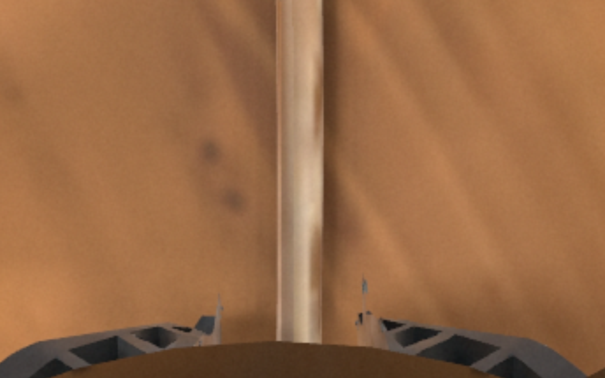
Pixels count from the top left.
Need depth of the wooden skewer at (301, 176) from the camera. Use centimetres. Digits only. 16.9
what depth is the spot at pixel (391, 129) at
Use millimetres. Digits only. 178
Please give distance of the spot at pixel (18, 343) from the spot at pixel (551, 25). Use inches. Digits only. 3.3
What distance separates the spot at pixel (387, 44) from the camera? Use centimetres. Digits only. 17.6
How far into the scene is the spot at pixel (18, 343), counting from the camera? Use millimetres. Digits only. 185
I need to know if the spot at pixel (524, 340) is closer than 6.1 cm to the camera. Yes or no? no
